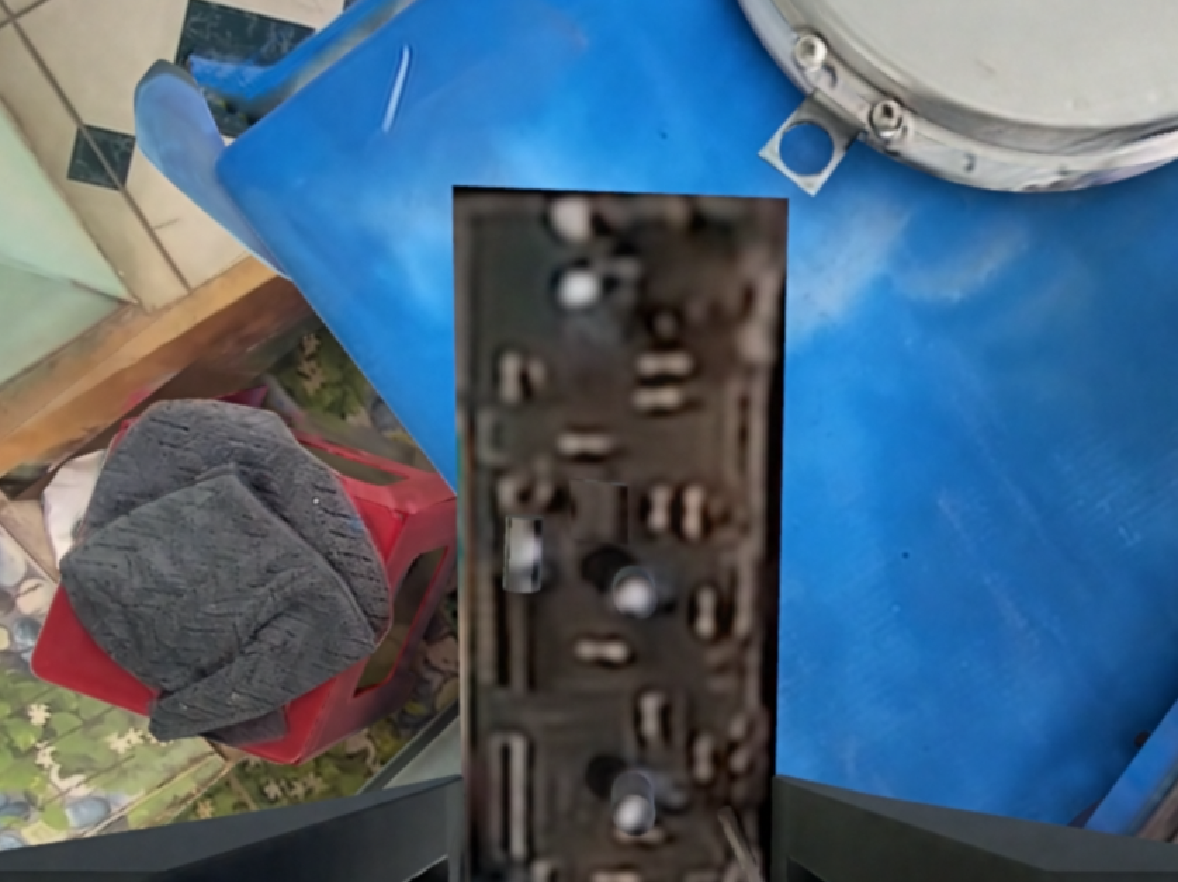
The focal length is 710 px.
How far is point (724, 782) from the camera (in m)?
0.109
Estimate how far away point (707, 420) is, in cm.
10.5
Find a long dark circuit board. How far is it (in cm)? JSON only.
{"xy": [662, 431], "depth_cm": 10.6}
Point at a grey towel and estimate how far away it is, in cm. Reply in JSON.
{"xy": [200, 547], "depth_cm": 53.0}
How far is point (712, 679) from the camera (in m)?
0.108
